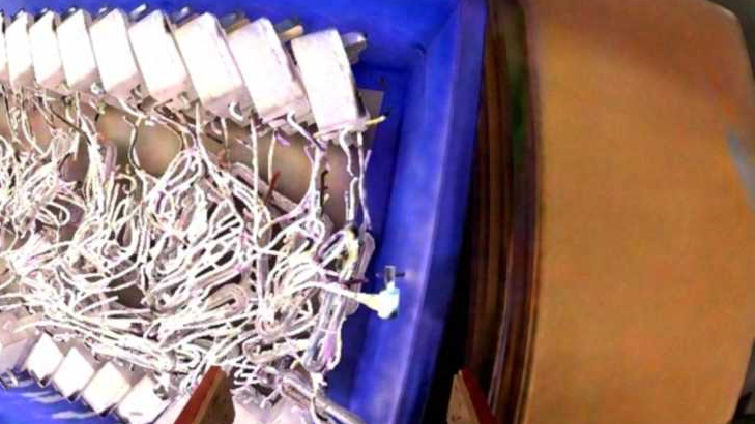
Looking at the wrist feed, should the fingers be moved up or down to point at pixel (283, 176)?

Up

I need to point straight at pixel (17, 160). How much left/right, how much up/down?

Left: 25.3 centimetres and up: 7.0 centimetres

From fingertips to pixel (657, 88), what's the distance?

About 28.4 centimetres

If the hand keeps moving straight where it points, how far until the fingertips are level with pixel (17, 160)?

About 10.7 centimetres

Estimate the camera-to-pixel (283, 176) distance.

About 25.2 centimetres

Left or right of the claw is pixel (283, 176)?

Left

